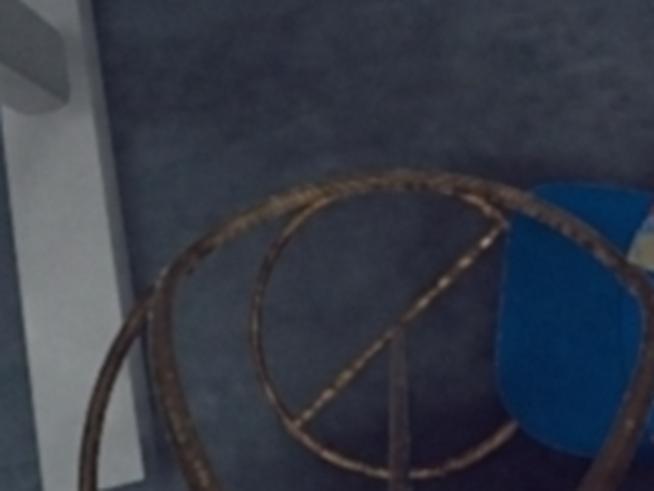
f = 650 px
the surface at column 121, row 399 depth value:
42 centimeters
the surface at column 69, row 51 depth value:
44 centimeters
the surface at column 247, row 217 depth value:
16 centimeters
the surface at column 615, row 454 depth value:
10 centimeters
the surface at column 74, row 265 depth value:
43 centimeters
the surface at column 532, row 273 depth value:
32 centimeters
